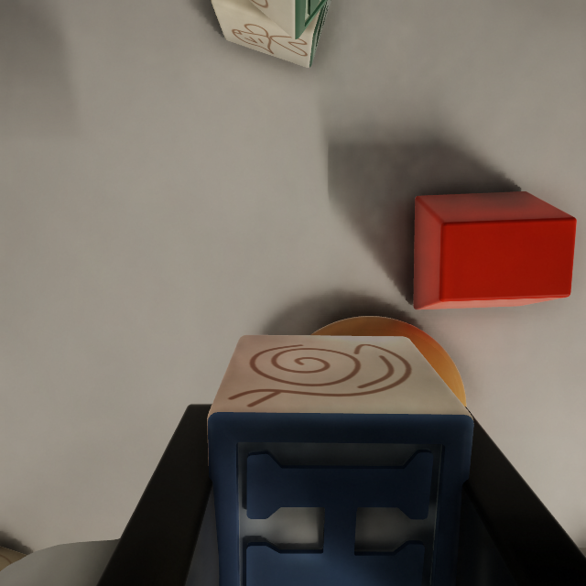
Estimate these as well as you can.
Estimate the camera's range to the red block seen at <489, 236>. Answer: about 13.5 centimetres
what is distance of pixel <135, 155> to the camera Answer: about 16.3 centimetres
Is the gap between the camera and pixel <158, 55> smaller than 30 centimetres? Yes or no? Answer: yes
i need the depth for pixel <357, 561> Answer: about 5.3 centimetres
How much is the distance from the red block seen at <489, 236> to pixel <310, 5>? Answer: about 7.9 centimetres
Pixel <43, 4> is how far from the camera? Answer: about 15.5 centimetres
